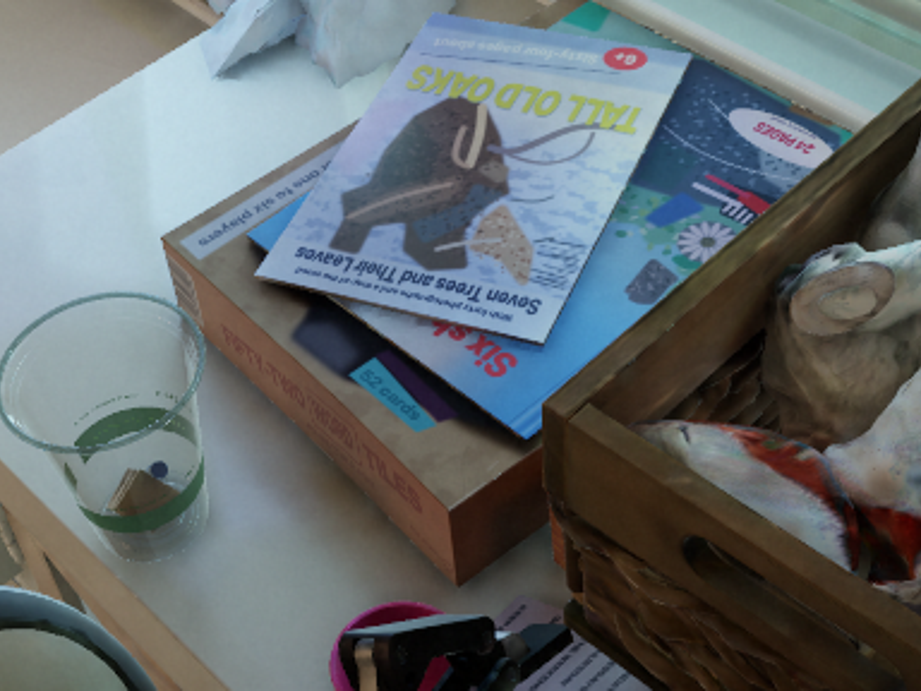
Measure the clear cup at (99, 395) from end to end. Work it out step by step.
Actual size: about 11.8 cm
Opposite edges: (98, 292), (102, 541)
Apparent size = sqrt((102 - 98)^2 + (541 - 292)^2) = 249 px
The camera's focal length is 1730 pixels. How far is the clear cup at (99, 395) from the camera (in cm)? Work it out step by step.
Depth = focal length * actual size / apparent size = 1730 * 11.8 / 249 = 82.0 cm
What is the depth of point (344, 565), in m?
0.812
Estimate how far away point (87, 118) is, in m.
1.071
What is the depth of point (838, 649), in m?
0.511
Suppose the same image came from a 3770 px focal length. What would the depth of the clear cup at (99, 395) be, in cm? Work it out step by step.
Depth = focal length * actual size / apparent size = 3770 * 11.8 / 249 = 178.7 cm
